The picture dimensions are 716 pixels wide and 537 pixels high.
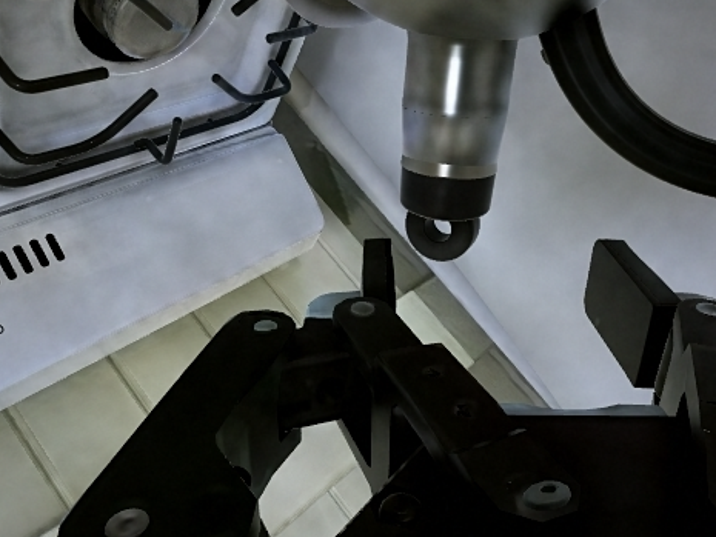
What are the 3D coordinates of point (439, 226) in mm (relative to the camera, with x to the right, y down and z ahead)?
(78, -40, 596)

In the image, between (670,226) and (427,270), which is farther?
(427,270)

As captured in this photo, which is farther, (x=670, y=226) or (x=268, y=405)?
(x=670, y=226)

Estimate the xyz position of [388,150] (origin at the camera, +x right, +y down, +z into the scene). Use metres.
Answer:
(0.030, -0.115, 0.605)

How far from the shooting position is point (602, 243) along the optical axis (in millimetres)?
158

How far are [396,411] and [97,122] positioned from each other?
41.7cm

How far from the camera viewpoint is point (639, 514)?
0.08 meters

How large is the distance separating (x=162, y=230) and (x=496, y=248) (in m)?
0.28

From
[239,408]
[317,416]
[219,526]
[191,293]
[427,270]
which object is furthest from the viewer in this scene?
[427,270]

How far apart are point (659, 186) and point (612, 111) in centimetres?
26.8

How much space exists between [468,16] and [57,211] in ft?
1.17

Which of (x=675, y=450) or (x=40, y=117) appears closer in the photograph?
(x=675, y=450)

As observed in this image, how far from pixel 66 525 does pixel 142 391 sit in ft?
1.54

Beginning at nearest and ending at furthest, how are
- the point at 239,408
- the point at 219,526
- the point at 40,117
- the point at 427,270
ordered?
the point at 219,526
the point at 239,408
the point at 40,117
the point at 427,270

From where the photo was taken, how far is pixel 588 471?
0.283ft

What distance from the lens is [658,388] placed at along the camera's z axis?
12.9cm

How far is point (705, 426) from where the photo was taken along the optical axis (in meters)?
0.09

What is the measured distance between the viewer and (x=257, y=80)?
520mm

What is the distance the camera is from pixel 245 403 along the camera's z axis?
0.10m

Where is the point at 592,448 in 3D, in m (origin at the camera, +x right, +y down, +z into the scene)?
(0.034, 0.026, 0.091)

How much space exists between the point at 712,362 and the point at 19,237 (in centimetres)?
42.5

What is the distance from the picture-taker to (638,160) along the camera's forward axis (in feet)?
0.67

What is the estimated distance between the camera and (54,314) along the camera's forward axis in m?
0.42
